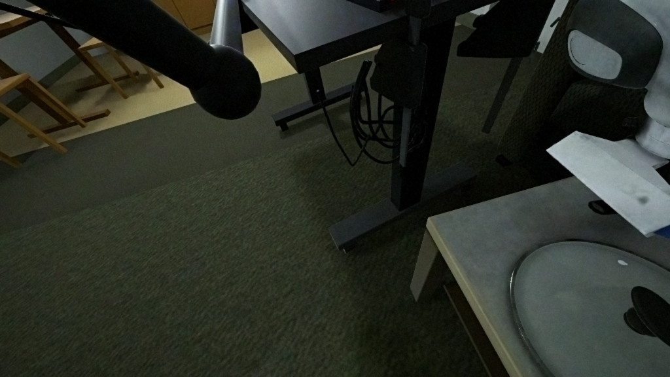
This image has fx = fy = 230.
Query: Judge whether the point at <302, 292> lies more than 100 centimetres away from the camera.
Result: Nope.
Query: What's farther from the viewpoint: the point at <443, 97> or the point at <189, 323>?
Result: Farther: the point at <443, 97>
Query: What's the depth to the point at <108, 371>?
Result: 76.8 centimetres.
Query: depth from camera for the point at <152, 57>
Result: About 11.8 centimetres from the camera.
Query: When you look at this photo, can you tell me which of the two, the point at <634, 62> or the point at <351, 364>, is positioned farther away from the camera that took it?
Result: The point at <351, 364> is further.
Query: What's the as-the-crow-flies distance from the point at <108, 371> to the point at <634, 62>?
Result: Close to 137.5 centimetres.
